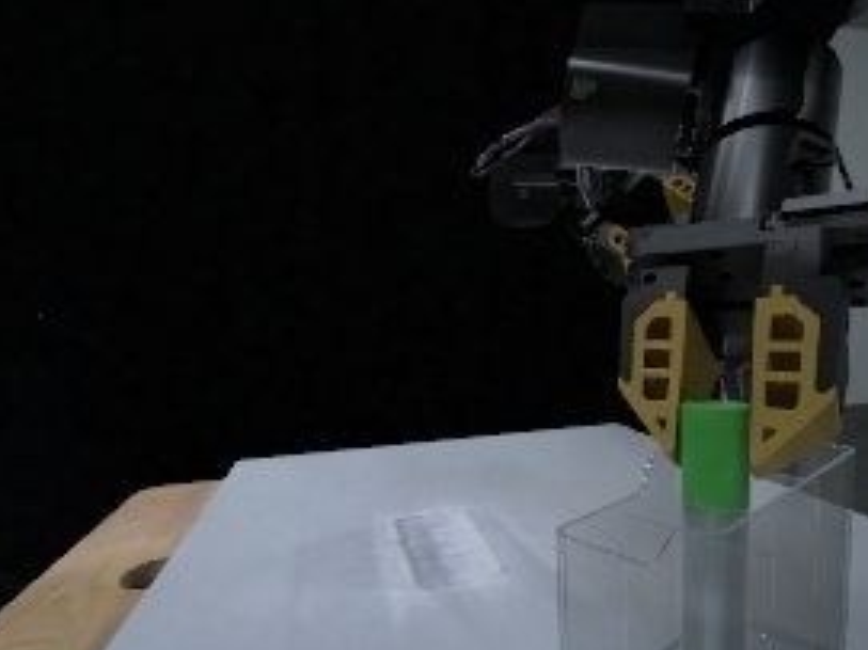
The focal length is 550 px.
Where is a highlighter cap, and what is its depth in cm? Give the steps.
Location: (725, 430)
Edges: (715, 401), (715, 509)
Span in pixels = 509 - 401 = 108 px
Actual span: about 4.0 cm
Distance = focal length * actual span / span in pixels = 550 * 4.0 / 108 = 20.4 cm
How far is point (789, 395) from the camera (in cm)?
19.7
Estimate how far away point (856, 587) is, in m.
0.31
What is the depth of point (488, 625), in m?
0.29
